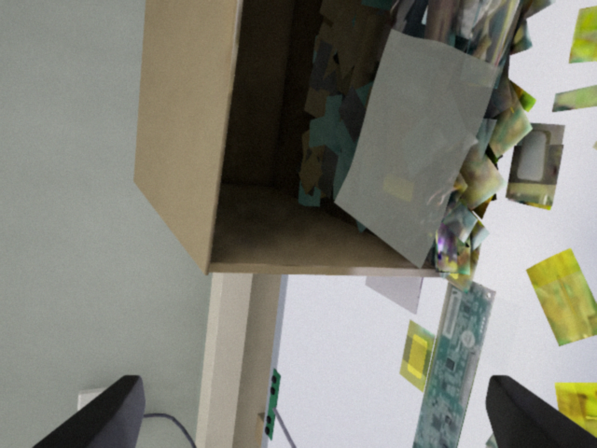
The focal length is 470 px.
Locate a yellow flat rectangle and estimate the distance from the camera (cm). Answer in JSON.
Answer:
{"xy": [414, 367], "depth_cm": 32.3}

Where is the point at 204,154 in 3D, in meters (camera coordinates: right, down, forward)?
(-0.049, -0.037, 0.246)

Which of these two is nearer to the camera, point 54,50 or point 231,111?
point 231,111

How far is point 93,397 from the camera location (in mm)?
741

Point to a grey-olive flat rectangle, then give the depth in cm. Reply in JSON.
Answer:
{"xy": [534, 189], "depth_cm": 24.5}

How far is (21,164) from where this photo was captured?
0.637m

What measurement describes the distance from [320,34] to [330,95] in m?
0.065

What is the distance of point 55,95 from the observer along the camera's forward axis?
0.636 m

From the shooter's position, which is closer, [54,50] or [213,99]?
[213,99]

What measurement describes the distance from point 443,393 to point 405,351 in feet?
0.136

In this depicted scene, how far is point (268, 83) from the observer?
516 millimetres

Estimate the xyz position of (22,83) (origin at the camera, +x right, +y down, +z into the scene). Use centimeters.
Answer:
(-36.4, -18.5, 61.7)

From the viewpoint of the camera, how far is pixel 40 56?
2.029 ft

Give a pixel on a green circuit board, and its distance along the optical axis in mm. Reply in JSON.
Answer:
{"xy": [457, 349], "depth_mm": 290}

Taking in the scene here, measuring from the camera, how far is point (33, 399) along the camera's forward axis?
2.338 ft

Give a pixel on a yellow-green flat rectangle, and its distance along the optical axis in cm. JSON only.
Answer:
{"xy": [562, 292], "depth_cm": 23.0}

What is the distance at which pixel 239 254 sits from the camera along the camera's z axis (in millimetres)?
263

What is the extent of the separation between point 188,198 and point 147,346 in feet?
1.896

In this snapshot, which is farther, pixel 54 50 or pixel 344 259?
pixel 54 50

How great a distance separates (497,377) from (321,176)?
0.315 m

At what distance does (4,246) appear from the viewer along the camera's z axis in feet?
2.131
